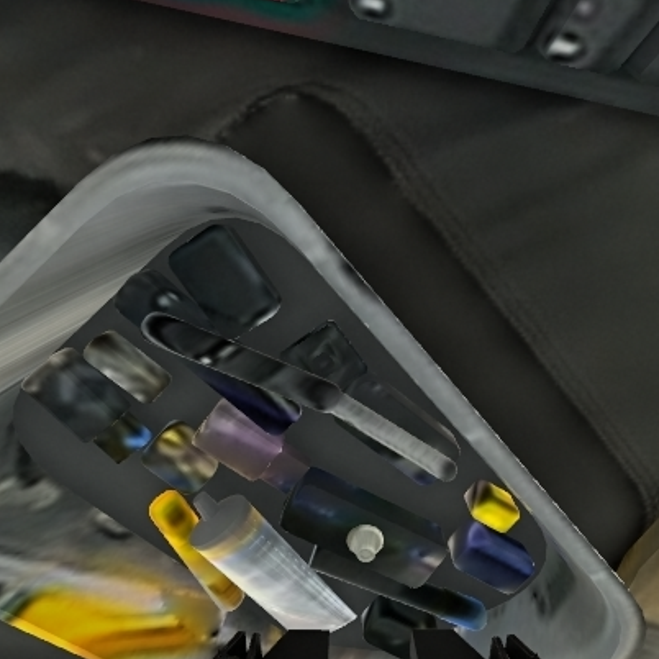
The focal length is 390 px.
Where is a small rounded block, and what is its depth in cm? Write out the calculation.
Pixel: (143, 381)
Opposite edges: (92, 339), (162, 392)
Size in the image = sqrt((162 - 92)^2 + (392 - 339)^2) = 88 px
Real size: about 2.2 cm
Distance from the camera = focal length * real size / size in the image = 390 * 2.2 / 88 = 9.8 cm
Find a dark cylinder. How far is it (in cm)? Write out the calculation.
Pixel: (410, 546)
Opposite edges: (350, 560), (380, 496)
Size in the image = sqrt((380 - 350)^2 + (560 - 496)^2) = 71 px
Real size: about 2.1 cm
Distance from the camera = focal length * real size / size in the image = 390 * 2.1 / 71 = 11.5 cm
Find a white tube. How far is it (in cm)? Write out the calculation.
Pixel: (294, 589)
Opposite edges: (242, 589), (288, 544)
Size in the image = sqrt((288 - 242)^2 + (589 - 544)^2) = 64 px
Real size: about 1.9 cm
Distance from the camera = focal length * real size / size in the image = 390 * 1.9 / 64 = 11.6 cm
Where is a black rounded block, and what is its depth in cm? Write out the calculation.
Pixel: (217, 254)
Opposite edges: (193, 236), (256, 326)
Size in the image = sqrt((256 - 193)^2 + (326 - 236)^2) = 110 px
Real size: about 2.6 cm
Distance from the camera = focal length * real size / size in the image = 390 * 2.6 / 110 = 9.2 cm
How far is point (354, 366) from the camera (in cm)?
10.5
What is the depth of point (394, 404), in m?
0.103
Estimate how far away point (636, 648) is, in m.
0.104
